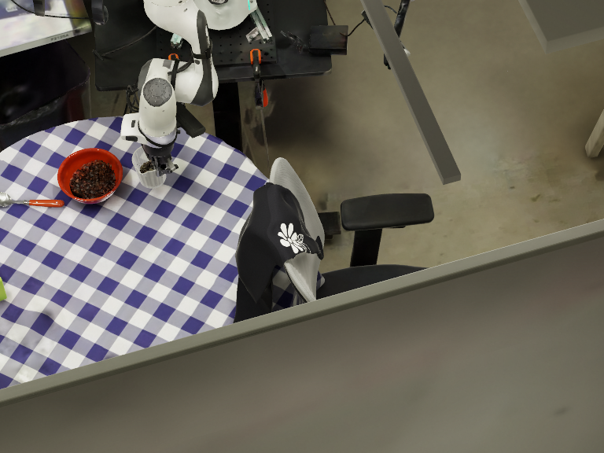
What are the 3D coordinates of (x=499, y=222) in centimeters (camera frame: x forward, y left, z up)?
(569.3, -58.0, 1.0)

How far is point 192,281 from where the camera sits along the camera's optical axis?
4711mm

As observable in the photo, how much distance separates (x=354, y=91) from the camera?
19.639 ft

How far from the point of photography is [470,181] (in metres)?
5.782

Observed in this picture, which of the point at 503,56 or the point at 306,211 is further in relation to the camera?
the point at 503,56

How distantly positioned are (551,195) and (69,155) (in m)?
1.593

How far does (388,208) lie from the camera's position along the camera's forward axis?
193.82 inches

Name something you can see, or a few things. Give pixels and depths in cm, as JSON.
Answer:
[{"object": "dark brown chunks", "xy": [109, 178], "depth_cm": 486.5}, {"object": "clear measuring cup", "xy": [154, 182], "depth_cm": 478.7}, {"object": "power brick", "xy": [329, 42], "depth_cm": 490.8}, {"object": "red handled spoon", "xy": [4, 199], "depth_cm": 486.4}, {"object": "black cloth", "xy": [272, 202], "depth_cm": 437.9}, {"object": "red bowl", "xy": [87, 155], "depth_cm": 488.7}]

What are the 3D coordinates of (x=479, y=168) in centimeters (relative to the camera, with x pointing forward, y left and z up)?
(580.8, -53.3, 17.4)

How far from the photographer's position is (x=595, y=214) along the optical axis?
5.704m

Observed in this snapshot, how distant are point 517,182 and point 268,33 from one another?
3.855 feet

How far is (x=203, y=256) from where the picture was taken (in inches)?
187.10

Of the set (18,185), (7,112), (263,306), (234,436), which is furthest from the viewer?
(7,112)

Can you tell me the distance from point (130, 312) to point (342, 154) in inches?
53.76

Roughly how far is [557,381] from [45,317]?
1.921m

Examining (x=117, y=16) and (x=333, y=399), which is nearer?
(x=333, y=399)

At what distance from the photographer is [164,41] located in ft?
16.243

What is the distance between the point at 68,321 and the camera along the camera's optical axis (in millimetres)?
4658
